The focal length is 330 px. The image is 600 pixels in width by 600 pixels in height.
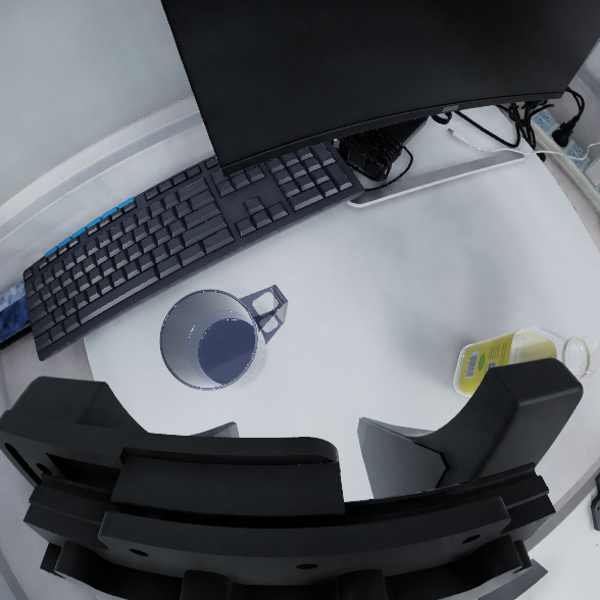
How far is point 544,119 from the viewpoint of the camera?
1.511ft

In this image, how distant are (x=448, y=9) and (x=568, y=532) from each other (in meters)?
0.68

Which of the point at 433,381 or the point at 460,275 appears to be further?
the point at 460,275

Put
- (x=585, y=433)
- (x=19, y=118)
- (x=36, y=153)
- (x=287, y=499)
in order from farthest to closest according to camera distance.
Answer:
(x=585, y=433)
(x=36, y=153)
(x=19, y=118)
(x=287, y=499)

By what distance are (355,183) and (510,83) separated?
0.811ft

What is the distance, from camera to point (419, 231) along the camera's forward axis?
0.36m

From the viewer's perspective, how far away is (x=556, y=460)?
33.1 centimetres

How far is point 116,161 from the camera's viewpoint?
29.8 centimetres

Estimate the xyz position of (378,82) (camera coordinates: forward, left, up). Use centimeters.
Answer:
(23.8, -7.0, 19.1)

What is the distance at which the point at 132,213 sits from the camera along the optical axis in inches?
13.37

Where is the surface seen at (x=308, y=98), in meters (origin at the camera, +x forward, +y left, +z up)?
(0.233, -0.008, 0.165)

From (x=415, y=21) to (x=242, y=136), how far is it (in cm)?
17.5

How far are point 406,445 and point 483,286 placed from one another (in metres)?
0.32

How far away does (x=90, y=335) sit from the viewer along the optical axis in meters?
0.32

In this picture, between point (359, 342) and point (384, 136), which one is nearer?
point (359, 342)

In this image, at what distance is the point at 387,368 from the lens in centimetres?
31.7

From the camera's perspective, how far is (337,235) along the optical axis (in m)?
0.35
